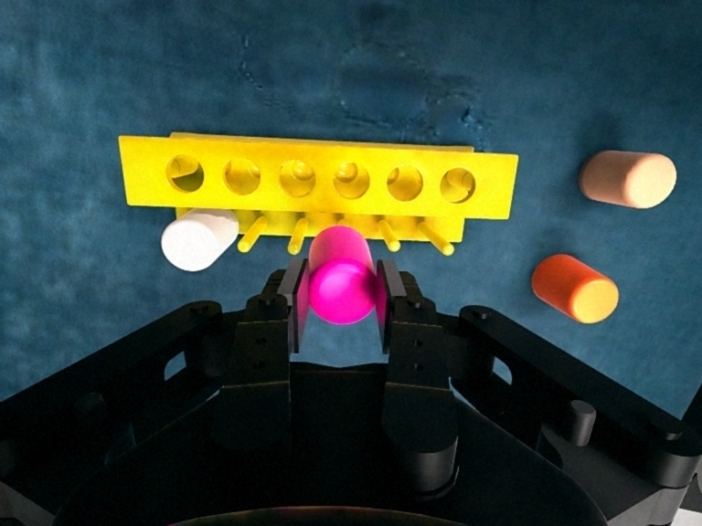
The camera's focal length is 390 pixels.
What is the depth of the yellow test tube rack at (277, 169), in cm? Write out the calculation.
True size: about 22.7 cm
Edge pixels: (125, 188), (509, 206)
Apparent size = sqrt((509 - 125)^2 + (206 - 188)^2) = 384 px
Distance from the camera = focal length * true size / apparent size = 390 * 22.7 / 384 = 23.1 cm
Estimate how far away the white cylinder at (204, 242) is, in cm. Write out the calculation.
True size: about 3.4 cm
Edge pixels: (186, 213), (216, 259)
Apparent size = sqrt((216 - 186)^2 + (259 - 213)^2) = 55 px
Distance from the camera = focal length * true size / apparent size = 390 * 3.4 / 55 = 24.1 cm
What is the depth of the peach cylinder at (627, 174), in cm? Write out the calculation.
True size: about 4.0 cm
Edge pixels: (625, 205), (629, 151)
Apparent size = sqrt((629 - 625)^2 + (205 - 151)^2) = 54 px
Distance from the camera = focal length * true size / apparent size = 390 * 4.0 / 54 = 28.9 cm
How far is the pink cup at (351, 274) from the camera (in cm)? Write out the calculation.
True size: about 2.7 cm
Edge pixels: (310, 274), (375, 274)
Apparent size = 375 - 310 = 65 px
Distance from the camera = focal length * true size / apparent size = 390 * 2.7 / 65 = 16.2 cm
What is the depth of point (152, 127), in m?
0.295
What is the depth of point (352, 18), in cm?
27.9
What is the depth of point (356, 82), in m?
0.292
